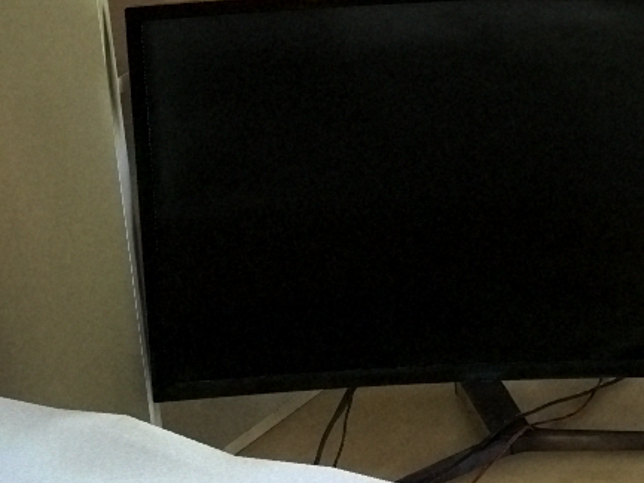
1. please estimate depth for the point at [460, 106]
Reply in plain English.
11.3 ft, roughly.
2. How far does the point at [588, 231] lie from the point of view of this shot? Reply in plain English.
Roughly 11.4 ft from the viewpoint.
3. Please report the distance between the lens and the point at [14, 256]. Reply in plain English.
The depth is 11.7 ft.
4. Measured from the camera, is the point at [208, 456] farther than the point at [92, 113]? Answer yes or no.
No.
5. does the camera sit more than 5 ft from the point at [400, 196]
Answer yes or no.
Yes.
